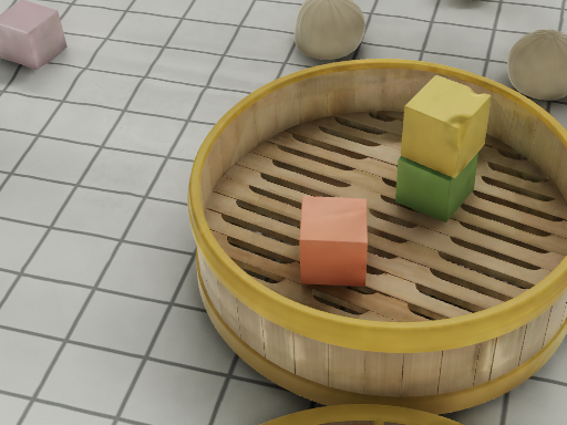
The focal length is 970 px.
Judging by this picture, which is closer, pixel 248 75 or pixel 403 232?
pixel 403 232

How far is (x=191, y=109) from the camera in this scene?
0.681 meters

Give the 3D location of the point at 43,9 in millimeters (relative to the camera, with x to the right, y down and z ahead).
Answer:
(-176, -150, 717)

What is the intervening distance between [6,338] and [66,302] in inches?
1.53

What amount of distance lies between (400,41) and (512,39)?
8.3 cm

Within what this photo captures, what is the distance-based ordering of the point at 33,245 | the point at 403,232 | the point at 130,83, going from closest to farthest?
the point at 403,232
the point at 33,245
the point at 130,83

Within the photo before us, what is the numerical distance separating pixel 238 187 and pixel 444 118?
0.441 ft

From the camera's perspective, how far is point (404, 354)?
1.512ft

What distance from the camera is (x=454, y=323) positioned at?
45.1cm

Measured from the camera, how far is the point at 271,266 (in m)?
0.534

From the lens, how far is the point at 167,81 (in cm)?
70.5

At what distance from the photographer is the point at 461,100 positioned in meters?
0.525

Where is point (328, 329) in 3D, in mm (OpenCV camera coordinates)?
(21, 55, 457)

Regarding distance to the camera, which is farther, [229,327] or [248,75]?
[248,75]

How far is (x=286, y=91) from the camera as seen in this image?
0.600 metres

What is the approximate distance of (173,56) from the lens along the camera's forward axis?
726mm

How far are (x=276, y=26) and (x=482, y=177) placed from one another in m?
0.243
